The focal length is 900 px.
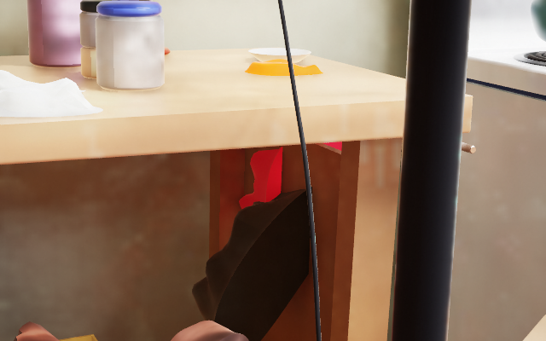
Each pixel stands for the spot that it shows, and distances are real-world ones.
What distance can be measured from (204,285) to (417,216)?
2.968 feet

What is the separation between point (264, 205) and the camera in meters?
1.337

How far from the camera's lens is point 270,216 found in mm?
1294

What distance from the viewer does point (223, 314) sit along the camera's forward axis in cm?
126.9

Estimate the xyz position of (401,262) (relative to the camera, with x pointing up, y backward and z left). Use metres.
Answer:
(-0.051, -0.502, -0.071)

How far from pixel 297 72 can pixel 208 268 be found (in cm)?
33.7

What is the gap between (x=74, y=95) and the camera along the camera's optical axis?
91.0cm

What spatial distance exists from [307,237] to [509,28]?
0.574 meters

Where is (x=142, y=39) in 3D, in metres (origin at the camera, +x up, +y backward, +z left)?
(0.150, -1.033, 0.150)

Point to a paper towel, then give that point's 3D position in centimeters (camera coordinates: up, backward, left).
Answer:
(13, 95), at (7.5, -89.2, 25.7)

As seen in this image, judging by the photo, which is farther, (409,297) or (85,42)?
(85,42)

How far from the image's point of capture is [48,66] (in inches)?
48.16

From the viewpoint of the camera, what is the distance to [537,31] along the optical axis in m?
1.310

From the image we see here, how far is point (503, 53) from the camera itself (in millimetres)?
1512

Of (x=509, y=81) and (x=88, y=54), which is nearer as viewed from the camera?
(x=88, y=54)

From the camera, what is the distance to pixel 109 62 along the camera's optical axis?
1.039 metres

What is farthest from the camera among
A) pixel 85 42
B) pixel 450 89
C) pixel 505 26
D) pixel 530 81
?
pixel 505 26

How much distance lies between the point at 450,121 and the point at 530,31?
1202mm
